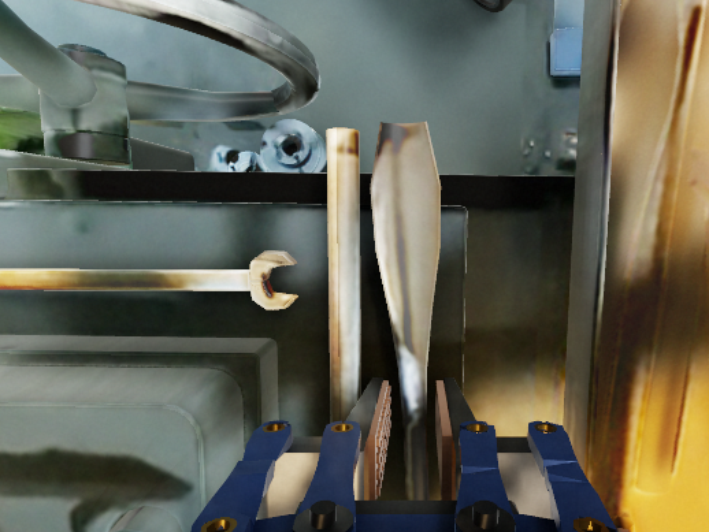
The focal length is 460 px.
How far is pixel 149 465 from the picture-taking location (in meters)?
0.156

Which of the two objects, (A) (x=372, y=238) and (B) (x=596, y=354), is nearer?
(B) (x=596, y=354)

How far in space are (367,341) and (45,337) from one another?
138 millimetres

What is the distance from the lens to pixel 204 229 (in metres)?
0.206

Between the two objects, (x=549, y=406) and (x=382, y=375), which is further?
(x=549, y=406)

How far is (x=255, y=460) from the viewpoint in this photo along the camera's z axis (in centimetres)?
11.3

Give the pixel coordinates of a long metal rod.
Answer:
[345, 186]

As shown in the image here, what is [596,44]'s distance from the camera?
0.157 m

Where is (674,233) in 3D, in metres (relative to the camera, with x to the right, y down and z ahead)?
(0.128, -0.013, 0.166)

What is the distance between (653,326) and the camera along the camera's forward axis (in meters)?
0.171

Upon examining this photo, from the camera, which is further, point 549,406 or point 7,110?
point 7,110

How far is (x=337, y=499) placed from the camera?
0.090 metres

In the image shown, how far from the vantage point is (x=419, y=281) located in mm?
177

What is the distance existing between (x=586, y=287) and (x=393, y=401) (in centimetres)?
9.6

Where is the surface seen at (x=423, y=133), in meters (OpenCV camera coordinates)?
(0.026, -0.049, 0.167)

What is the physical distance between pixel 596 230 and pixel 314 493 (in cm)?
12.6

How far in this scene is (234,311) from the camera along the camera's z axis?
20.9cm

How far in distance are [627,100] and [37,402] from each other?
229 mm

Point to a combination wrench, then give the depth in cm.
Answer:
(129, 281), 20.7 cm
